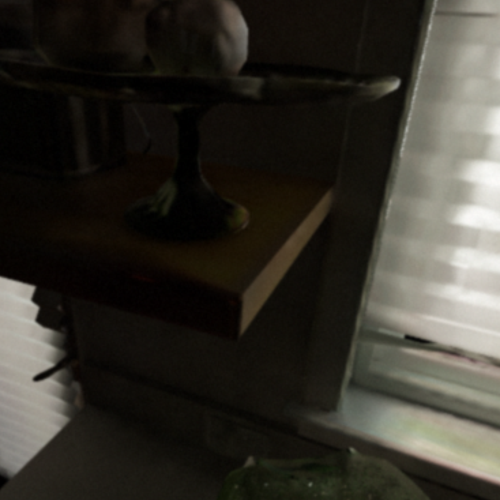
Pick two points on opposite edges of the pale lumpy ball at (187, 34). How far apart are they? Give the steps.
Real size ≈ 5.6 cm
Endpoints: (144, 34), (247, 34)
Size in pixels = 247 - 144 = 103 px
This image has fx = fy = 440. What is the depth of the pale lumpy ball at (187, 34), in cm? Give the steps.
Depth = focal length × real size / size in pixels = 440 × 5.6 / 103 = 23.9 cm
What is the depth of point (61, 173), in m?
0.46
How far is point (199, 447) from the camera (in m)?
0.82
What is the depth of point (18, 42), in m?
0.41
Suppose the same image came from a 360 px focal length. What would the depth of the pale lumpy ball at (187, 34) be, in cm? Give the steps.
Depth = focal length × real size / size in pixels = 360 × 5.6 / 103 = 19.6 cm
